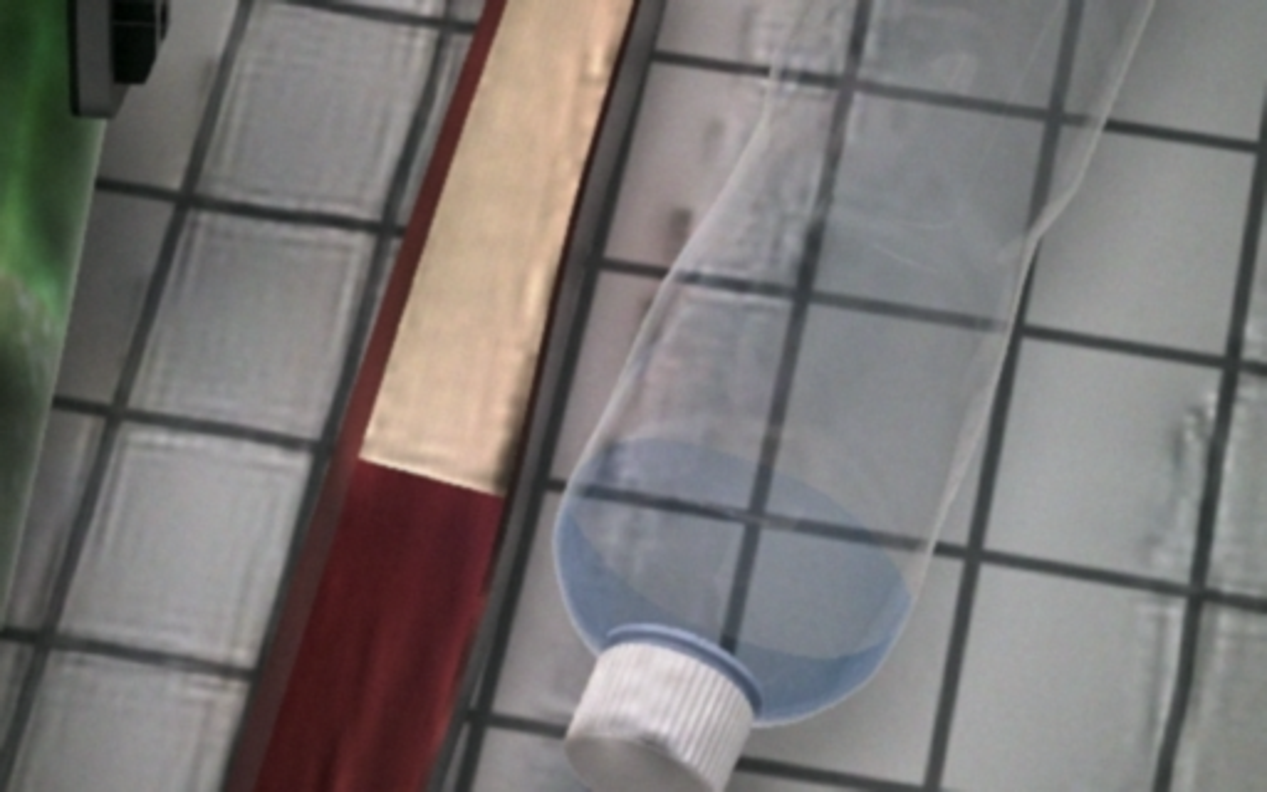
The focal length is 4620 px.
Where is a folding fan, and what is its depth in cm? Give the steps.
Pixel: (350, 696)
Endpoints: (359, 369), (544, 427)
Size in pixels = sqrt((544 - 359)^2 + (427 - 369)^2) = 194 px
True size: about 3.3 cm
Distance from the camera = focal length * true size / size in pixels = 4620 * 3.3 / 194 = 78.6 cm
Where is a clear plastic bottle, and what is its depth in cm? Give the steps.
Pixel: (852, 278)
Endpoints: (680, 254), (996, 380)
Size in pixels = sqrt((996 - 680)^2 + (380 - 254)^2) = 340 px
True size: about 5.7 cm
Distance from the camera = focal length * true size / size in pixels = 4620 * 5.7 / 340 = 77.5 cm
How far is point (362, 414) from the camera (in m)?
0.793
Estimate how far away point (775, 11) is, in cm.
85.9
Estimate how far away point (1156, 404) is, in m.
0.810
